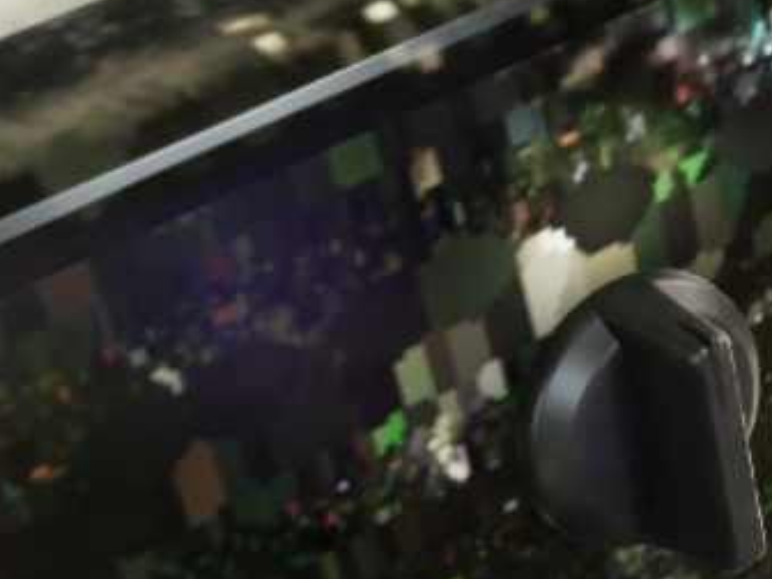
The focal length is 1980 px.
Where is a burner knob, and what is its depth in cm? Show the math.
Pixel: (619, 384)
Edge pixels: (632, 273), (642, 544)
Size in the image = sqrt((642 - 632)^2 + (544 - 273)^2) = 271 px
Physical size: about 4.2 cm
Depth = focal length * physical size / size in the image = 1980 * 4.2 / 271 = 30.7 cm
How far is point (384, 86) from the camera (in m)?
0.260
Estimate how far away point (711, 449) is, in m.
0.282
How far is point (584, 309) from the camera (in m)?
0.287
